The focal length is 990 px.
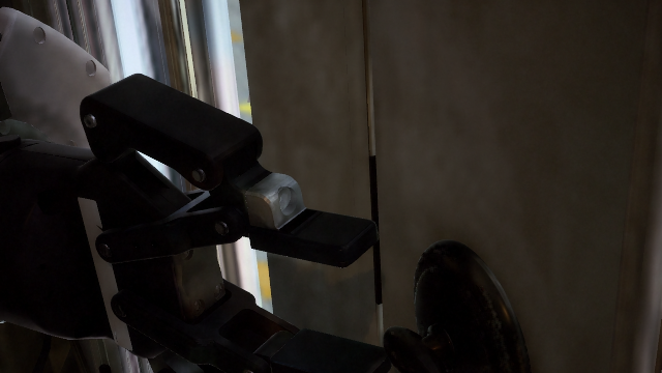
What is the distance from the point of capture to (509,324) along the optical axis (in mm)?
283

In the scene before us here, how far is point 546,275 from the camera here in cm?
26.3

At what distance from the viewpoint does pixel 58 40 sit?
16.91 inches

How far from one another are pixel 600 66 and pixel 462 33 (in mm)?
58

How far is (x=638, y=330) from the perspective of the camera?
0.777 feet

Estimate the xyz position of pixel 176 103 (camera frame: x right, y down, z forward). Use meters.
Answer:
(-0.052, -0.028, 0.336)

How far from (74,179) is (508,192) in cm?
16.7

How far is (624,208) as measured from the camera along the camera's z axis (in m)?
0.225

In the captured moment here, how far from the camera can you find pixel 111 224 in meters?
0.358

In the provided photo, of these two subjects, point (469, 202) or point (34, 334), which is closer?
point (469, 202)

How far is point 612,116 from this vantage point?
220mm

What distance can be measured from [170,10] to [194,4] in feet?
0.049

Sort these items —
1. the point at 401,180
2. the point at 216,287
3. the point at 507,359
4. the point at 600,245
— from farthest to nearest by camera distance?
1. the point at 216,287
2. the point at 401,180
3. the point at 507,359
4. the point at 600,245

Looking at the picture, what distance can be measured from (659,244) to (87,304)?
23.3 centimetres

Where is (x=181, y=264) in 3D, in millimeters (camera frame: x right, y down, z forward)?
(-52, 27, 348)

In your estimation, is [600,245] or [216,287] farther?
[216,287]

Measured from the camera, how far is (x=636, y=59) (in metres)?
0.208

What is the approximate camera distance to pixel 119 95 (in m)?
0.336

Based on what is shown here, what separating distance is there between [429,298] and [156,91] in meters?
0.117

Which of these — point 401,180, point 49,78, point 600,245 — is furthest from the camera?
point 49,78

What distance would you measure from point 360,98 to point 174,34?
0.266 metres

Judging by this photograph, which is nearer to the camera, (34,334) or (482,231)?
(482,231)

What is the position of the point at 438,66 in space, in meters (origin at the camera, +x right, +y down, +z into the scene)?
(0.031, -0.035, 0.287)
